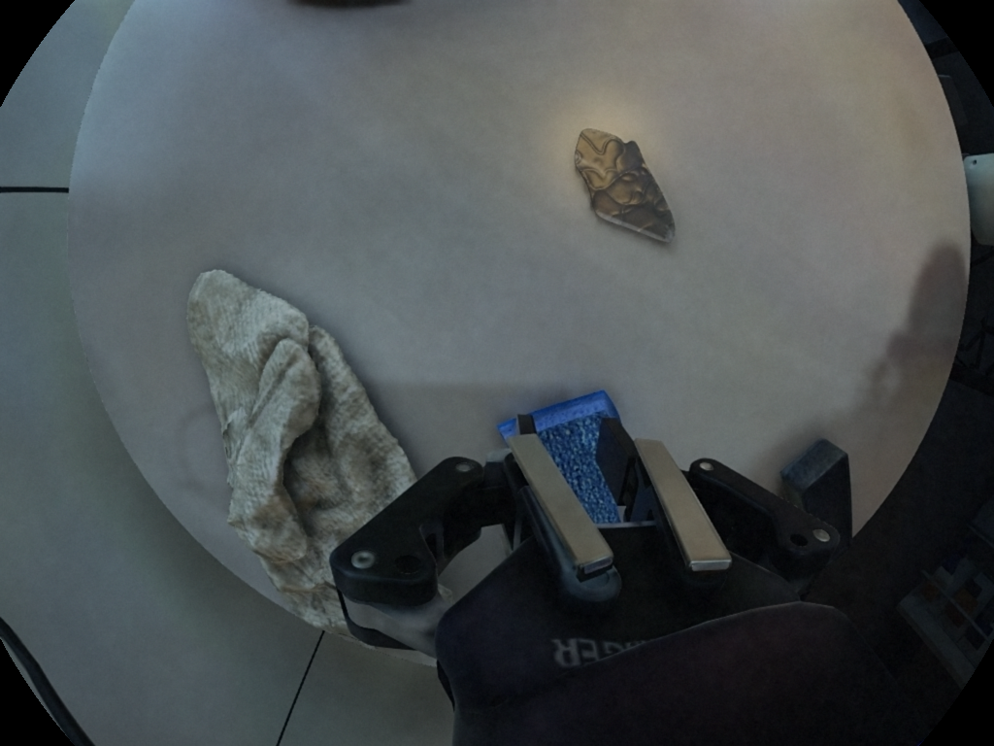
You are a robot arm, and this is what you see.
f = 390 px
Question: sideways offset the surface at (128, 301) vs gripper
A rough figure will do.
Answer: left 32 cm

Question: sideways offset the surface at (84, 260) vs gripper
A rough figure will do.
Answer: left 39 cm

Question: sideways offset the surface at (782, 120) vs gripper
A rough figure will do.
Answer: right 16 cm

